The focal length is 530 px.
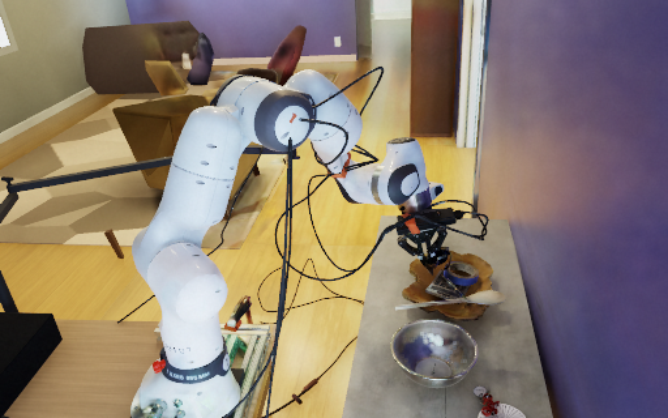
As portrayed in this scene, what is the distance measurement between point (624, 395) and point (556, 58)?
0.743 meters

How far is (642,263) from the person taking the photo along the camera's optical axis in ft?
2.399

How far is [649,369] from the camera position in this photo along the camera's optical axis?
70.9 cm

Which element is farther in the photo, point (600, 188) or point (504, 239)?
point (504, 239)

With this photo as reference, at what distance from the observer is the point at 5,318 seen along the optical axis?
133.7 cm

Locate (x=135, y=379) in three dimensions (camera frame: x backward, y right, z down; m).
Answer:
(-1.251, -0.471, 0.403)

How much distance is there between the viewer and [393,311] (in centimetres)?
145.0

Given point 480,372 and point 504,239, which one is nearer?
point 480,372

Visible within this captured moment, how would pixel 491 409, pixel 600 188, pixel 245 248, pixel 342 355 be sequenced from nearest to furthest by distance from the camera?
pixel 600 188 → pixel 491 409 → pixel 342 355 → pixel 245 248

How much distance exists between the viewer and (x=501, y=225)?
1.811 m

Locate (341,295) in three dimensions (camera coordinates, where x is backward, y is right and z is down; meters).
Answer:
(-2.723, 0.037, 0.447)

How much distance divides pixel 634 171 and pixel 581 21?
1.315ft

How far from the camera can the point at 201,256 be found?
91.6cm

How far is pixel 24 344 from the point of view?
124.7 centimetres

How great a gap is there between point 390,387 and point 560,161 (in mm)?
633

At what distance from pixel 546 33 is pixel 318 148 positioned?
670 mm

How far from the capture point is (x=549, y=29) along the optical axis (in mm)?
1258
